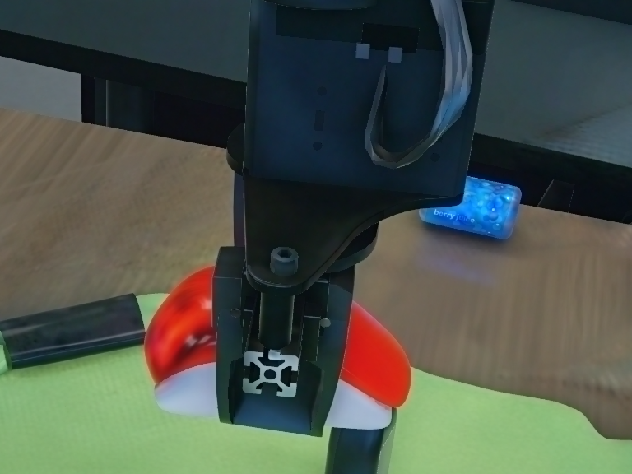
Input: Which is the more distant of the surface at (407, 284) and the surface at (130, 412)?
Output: surface at (407, 284)
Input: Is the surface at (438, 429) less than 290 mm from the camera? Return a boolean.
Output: False
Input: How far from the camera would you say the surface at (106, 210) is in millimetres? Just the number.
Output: 492
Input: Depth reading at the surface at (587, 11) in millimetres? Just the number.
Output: 892
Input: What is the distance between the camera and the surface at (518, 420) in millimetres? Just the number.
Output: 409
